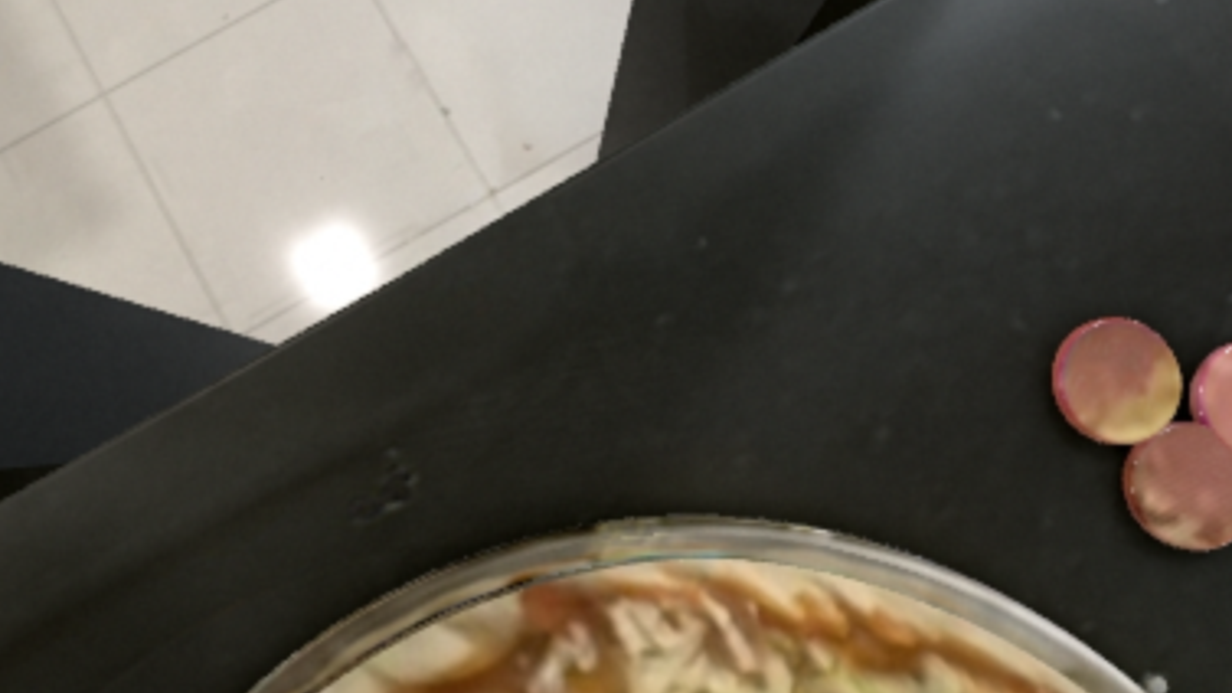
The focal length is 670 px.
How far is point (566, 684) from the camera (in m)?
0.163
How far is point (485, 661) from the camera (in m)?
0.168
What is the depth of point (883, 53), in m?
0.201
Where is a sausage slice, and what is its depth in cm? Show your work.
Position in the image: (1138, 387)
Edge pixels: (1117, 317), (1117, 444)
Size in the image = 444 - 317 = 127 px
Actual size ≈ 3.6 cm
Depth = focal length * actual size / size in the image = 670 * 3.6 / 127 = 19.0 cm
